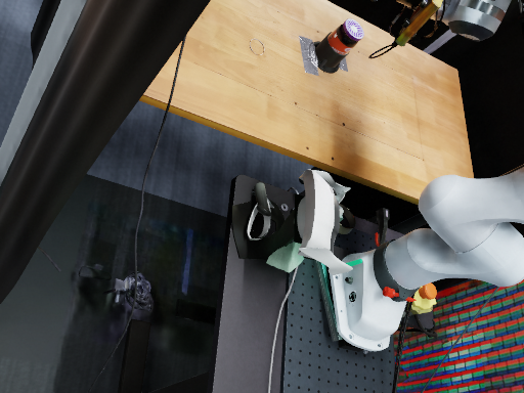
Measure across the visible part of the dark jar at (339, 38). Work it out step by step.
Actual span: about 6.8 cm
Edges: (332, 31), (350, 50)
Apparent span = sqrt((350 - 332)^2 + (50 - 31)^2) = 26 px
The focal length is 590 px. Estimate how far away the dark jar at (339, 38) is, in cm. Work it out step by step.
Distance = focal length * actual span / apparent span = 590 * 6.8 / 26 = 154.3 cm
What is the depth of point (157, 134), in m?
2.344
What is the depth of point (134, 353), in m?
1.849
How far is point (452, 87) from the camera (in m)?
2.007
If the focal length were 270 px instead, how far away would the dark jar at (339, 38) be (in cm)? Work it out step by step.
Distance = focal length * actual span / apparent span = 270 * 6.8 / 26 = 70.6 cm
